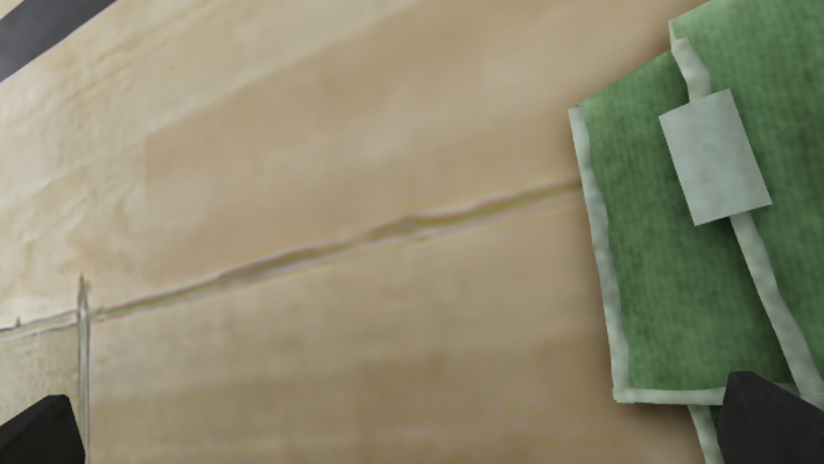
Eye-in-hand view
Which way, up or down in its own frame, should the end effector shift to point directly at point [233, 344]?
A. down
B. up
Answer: A
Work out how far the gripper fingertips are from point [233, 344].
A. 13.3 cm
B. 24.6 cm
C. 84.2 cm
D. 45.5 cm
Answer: A
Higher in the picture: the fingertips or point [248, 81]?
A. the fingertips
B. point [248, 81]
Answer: B
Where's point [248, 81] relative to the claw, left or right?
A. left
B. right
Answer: A
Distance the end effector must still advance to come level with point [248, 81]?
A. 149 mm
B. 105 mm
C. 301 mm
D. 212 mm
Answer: A
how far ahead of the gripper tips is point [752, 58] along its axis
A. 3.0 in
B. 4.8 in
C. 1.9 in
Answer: C
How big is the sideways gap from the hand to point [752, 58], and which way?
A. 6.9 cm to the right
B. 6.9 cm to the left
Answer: A
